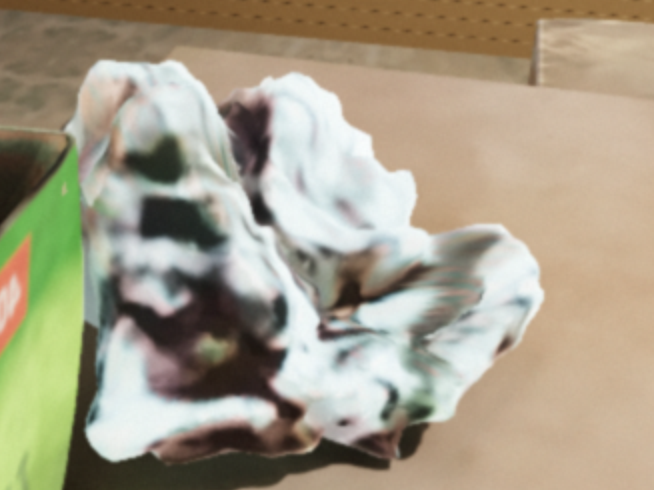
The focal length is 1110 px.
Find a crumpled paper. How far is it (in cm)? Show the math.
Position in the image: (277, 217)
Edge pixels: (298, 74), (305, 451)
Size in the image = sqrt((305 - 298)^2 + (451 - 74)^2) = 377 px
Real size ≈ 8.1 cm
Distance = focal length * real size / size in the image = 1110 * 8.1 / 377 = 23.8 cm
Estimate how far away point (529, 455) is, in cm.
24.1
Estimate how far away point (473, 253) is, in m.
0.24
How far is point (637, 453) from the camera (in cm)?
24.3
